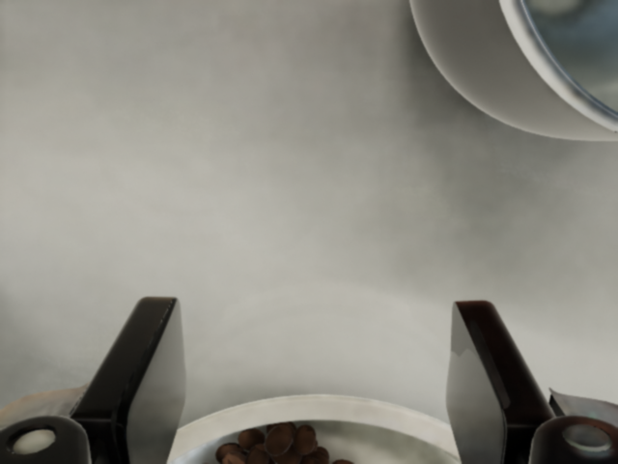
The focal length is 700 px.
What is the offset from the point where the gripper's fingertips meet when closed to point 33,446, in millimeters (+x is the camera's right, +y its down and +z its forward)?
(-32, 4, -50)

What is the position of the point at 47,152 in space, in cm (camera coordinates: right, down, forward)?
(-8.6, -2.6, 23.0)

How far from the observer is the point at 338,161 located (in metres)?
0.229

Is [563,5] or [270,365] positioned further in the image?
[270,365]

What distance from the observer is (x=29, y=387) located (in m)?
0.251

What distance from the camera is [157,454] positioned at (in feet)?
0.348

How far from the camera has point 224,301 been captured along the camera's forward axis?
0.793ft

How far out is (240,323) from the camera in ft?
0.799

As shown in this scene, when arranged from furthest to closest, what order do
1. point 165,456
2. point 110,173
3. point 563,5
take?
point 110,173, point 563,5, point 165,456

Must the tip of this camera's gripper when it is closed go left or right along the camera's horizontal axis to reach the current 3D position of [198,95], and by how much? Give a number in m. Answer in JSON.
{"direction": "left", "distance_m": 0.037}

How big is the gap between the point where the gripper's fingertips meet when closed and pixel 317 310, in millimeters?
113

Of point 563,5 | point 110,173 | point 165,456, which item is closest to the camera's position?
point 165,456

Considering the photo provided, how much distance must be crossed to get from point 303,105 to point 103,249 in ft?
0.275

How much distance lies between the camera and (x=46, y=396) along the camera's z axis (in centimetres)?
9.7

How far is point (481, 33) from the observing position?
0.439 ft

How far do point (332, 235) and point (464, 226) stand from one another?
0.044m

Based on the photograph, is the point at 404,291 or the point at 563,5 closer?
the point at 563,5

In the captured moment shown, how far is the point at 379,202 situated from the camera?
0.761 ft

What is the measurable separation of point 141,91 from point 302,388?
11.6cm

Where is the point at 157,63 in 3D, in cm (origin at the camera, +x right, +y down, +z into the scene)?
(-4.8, -5.4, 22.3)

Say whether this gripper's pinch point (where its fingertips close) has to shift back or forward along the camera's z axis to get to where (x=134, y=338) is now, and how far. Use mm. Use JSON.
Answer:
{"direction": "back", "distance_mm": 23}

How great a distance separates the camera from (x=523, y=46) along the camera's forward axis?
0.381ft

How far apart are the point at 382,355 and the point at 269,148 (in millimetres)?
82

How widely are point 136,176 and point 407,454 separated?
136mm

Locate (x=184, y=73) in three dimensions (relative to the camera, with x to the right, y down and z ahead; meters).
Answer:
(-0.040, -0.051, 0.223)

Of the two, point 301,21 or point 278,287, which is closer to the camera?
point 301,21
